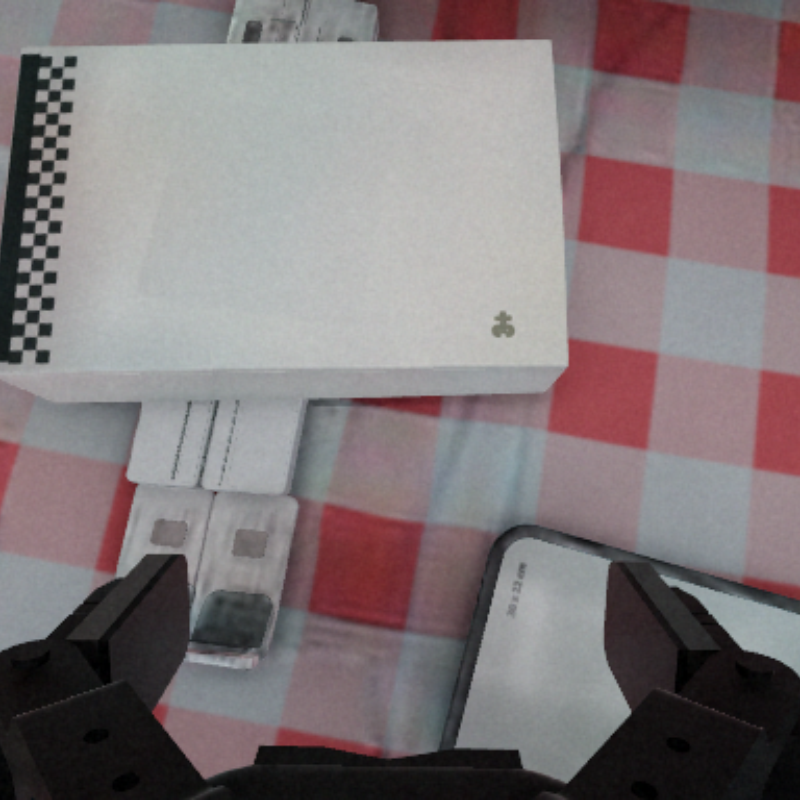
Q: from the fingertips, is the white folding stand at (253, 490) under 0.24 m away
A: yes
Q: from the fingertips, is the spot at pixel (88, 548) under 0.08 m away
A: no
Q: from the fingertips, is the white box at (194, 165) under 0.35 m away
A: yes
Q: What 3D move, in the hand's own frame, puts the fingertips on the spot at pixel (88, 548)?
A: 0.121 m left; 0.037 m down; 0.115 m forward
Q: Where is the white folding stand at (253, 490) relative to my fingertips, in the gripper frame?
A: 0.056 m left; 0.013 m down; 0.111 m forward
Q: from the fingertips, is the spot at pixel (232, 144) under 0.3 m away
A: yes
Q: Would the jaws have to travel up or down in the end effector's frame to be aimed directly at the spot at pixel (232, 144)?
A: up
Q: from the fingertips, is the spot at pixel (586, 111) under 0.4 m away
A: yes
